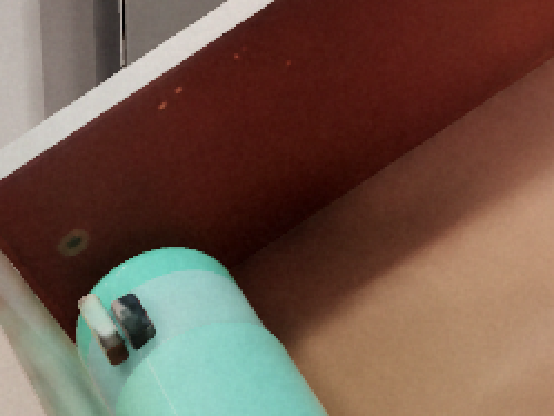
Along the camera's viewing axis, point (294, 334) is 32 inches out.
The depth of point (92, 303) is 31 inches.
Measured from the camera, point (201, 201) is 33 inches away.
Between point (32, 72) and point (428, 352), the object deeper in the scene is point (32, 72).
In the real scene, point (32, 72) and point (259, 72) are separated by 19 inches, point to point.
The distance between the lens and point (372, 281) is 33 inches.
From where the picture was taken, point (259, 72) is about 32 inches away.
